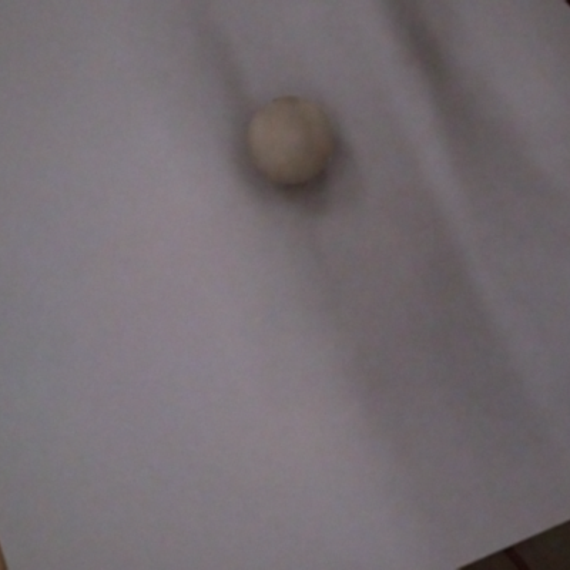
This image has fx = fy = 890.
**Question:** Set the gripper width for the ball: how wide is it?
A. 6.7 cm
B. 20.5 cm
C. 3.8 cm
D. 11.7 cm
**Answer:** C

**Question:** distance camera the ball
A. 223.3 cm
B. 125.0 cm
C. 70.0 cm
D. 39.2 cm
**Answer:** D

